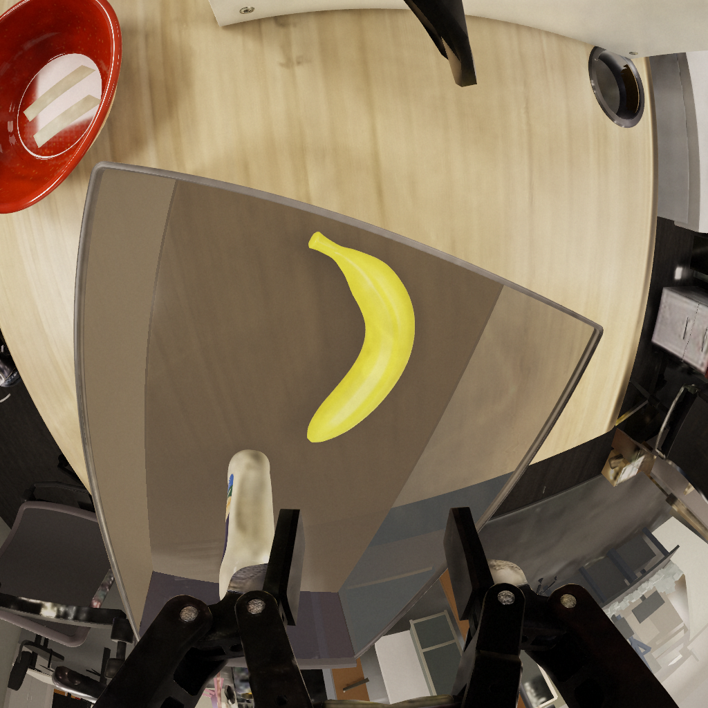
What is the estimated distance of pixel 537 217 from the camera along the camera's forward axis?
27.0cm

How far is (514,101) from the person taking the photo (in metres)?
0.220

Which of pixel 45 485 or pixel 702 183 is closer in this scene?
pixel 702 183

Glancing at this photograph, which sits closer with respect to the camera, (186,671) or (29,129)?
(186,671)

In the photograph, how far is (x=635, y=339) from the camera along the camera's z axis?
364 millimetres

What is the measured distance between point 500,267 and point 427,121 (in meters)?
0.136

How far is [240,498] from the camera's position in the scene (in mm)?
259

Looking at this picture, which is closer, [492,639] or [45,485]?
[492,639]

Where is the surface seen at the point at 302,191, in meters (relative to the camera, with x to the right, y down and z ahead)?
(-0.036, -0.113, 0.230)

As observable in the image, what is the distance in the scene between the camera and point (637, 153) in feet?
0.831

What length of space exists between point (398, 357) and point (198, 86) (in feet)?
0.799

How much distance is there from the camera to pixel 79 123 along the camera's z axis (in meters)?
0.166

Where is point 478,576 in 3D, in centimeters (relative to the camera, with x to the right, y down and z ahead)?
(3.7, 6.6, 8.7)

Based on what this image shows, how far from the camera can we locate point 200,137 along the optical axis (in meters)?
0.198

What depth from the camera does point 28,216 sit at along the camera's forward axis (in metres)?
0.185

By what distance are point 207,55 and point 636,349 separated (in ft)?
1.809

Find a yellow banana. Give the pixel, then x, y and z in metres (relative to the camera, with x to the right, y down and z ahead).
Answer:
(388, 295), at (0.023, -0.039, 0.238)

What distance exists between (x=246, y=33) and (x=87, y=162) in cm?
14.5
